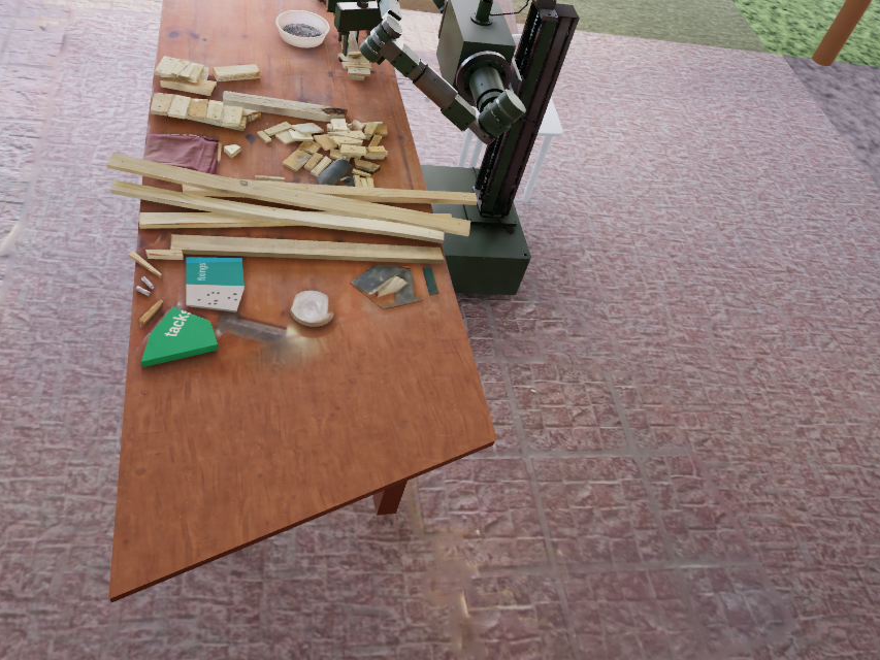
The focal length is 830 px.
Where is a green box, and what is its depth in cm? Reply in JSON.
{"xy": [189, 327], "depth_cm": 179.6}
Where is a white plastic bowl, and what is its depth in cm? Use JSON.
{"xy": [293, 18], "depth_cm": 273.9}
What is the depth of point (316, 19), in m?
2.74
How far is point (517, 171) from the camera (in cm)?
293.6
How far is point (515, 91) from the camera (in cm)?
263.9
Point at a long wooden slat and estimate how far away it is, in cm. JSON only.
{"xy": [290, 199], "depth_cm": 211.3}
